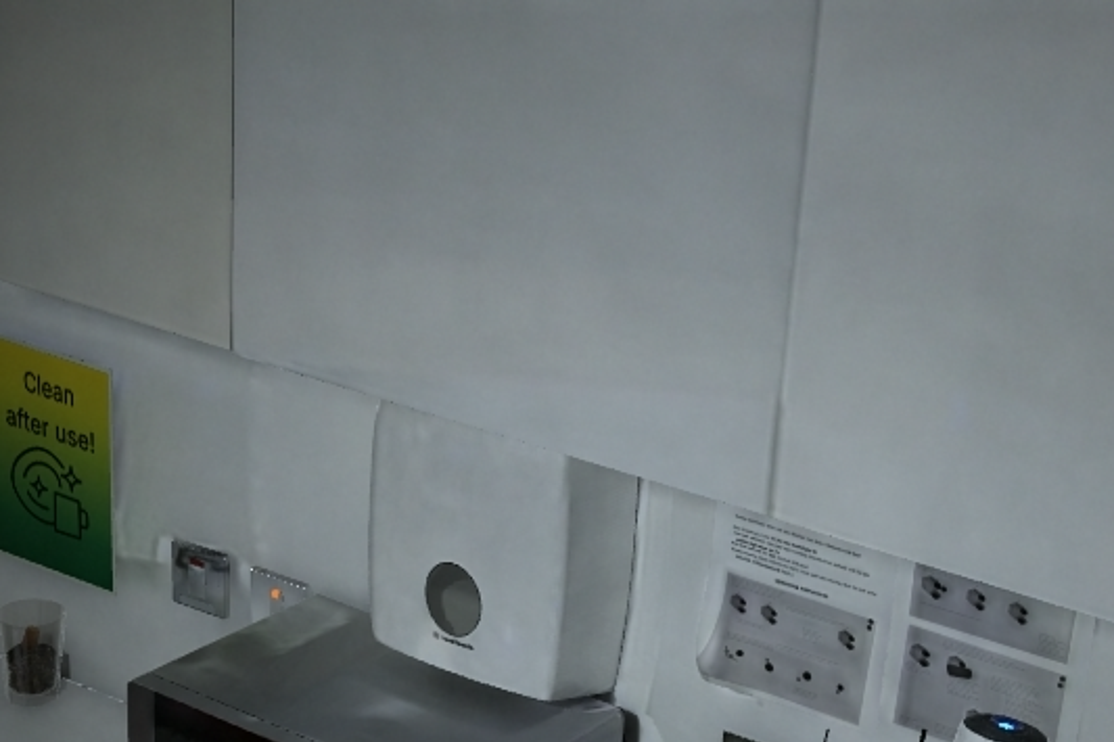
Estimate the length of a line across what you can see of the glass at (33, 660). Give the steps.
Physical span ≈ 13.5 cm
Opposite edges: (33, 597), (33, 705)
Apparent span = 705 - 597 = 108 px
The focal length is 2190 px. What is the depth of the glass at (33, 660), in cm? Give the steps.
Depth = focal length * physical span / apparent span = 2190 * 13.5 / 108 = 273.8 cm
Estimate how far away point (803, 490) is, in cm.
184.3
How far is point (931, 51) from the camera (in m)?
1.678
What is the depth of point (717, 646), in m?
2.282
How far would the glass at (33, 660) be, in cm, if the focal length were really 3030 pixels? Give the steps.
Depth = focal length * physical span / apparent span = 3030 * 13.5 / 108 = 378.8 cm
